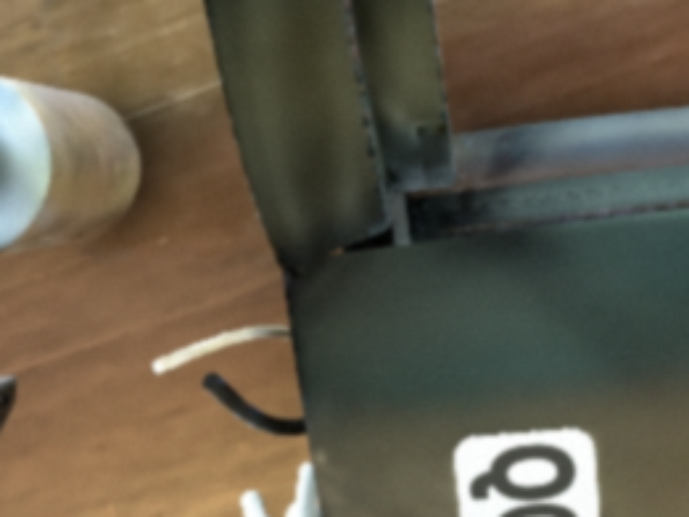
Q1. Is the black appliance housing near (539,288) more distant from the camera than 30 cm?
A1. No

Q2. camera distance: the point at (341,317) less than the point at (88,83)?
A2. Yes

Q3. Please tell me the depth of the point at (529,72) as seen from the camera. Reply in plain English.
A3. Close to 25.2 cm.

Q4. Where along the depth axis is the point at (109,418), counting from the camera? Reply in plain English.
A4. Somewhere near 27.0 cm.

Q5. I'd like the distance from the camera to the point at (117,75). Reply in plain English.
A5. Depth: 26.3 cm.

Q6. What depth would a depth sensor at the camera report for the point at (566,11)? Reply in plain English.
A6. Roughly 25.0 cm.

